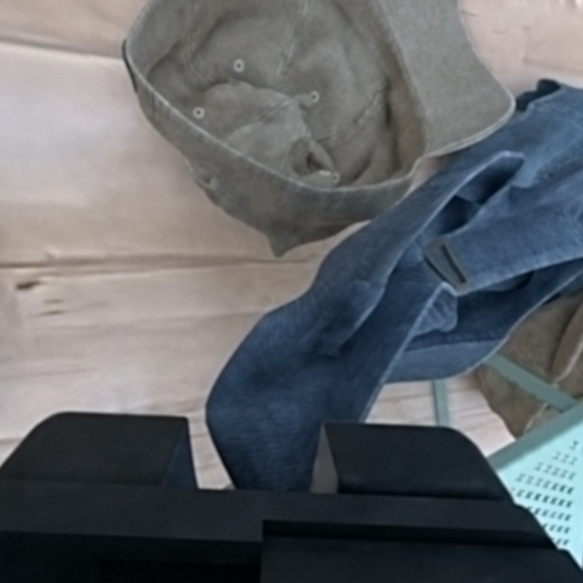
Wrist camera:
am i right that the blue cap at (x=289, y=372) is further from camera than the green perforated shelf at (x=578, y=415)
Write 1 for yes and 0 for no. 0
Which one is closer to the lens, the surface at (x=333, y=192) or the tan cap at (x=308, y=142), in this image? the surface at (x=333, y=192)
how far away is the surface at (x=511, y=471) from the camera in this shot 256 millimeters
